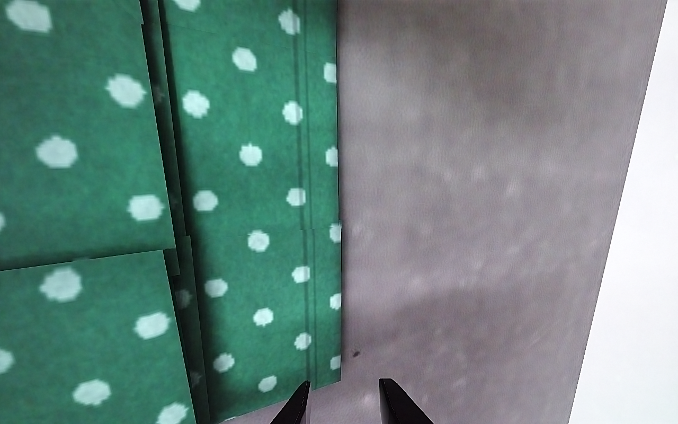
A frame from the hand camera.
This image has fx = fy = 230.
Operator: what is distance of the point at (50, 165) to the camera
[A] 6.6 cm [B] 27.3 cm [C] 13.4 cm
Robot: A
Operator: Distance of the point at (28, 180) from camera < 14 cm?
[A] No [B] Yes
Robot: B
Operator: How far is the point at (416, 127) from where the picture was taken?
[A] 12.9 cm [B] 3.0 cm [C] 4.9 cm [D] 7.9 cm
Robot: A
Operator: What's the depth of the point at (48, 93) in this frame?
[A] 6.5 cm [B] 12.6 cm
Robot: A
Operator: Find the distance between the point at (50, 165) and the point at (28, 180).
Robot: 0.7 cm.
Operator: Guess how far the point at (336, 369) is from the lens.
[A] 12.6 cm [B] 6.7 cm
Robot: A
